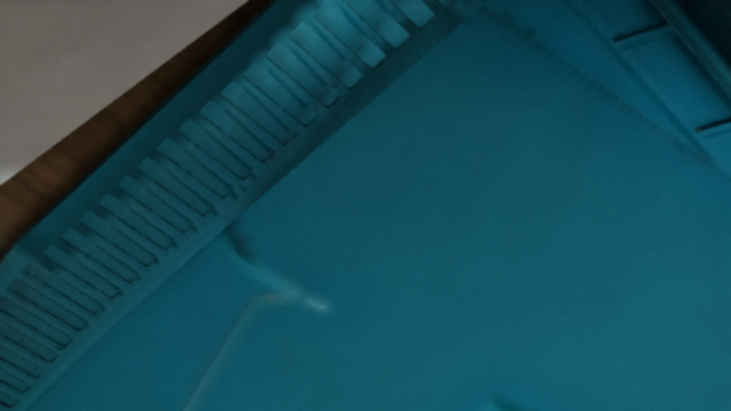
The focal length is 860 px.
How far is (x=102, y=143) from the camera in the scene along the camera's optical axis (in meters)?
0.18

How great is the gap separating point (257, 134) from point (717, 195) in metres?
0.11

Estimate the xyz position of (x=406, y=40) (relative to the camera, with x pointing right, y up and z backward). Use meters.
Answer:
(0.008, 0.033, -0.173)

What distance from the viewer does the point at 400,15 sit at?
0.17m

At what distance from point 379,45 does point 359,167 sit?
29mm

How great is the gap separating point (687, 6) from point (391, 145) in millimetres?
65

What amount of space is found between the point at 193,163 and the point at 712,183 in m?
0.12

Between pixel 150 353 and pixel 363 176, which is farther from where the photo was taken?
pixel 150 353

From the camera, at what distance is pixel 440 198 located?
0.20 meters

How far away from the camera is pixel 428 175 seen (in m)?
0.19

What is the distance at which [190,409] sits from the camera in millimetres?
227

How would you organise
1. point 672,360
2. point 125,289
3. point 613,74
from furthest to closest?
point 672,360, point 125,289, point 613,74

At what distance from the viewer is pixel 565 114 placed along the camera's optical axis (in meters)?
0.18

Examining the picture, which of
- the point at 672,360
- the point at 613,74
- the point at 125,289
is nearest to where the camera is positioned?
the point at 613,74

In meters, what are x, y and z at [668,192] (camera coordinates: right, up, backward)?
(0.070, 0.003, -0.198)

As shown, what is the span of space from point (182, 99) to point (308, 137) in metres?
0.03

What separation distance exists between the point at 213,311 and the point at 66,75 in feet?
0.24

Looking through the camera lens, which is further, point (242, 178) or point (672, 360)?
point (672, 360)

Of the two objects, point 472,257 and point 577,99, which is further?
point 472,257

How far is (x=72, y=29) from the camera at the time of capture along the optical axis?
0.15m

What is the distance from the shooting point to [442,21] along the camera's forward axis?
170 millimetres

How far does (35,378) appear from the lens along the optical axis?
8.51 inches

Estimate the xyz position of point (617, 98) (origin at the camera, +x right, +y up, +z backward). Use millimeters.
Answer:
(54, 23, -184)
